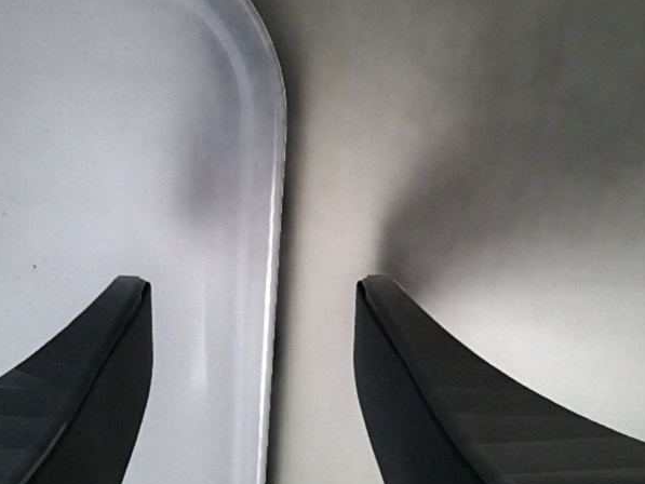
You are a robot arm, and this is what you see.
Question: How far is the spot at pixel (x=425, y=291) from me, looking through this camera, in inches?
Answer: About 5.2 inches

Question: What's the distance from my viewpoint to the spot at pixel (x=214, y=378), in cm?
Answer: About 16.2 centimeters

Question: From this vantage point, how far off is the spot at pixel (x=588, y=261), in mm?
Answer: About 116 millimeters

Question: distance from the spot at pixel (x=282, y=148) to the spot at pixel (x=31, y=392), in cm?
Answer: About 6.0 centimeters

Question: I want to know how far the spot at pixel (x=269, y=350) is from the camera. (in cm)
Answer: About 13.6 centimeters

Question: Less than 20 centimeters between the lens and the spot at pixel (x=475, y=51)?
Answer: Yes

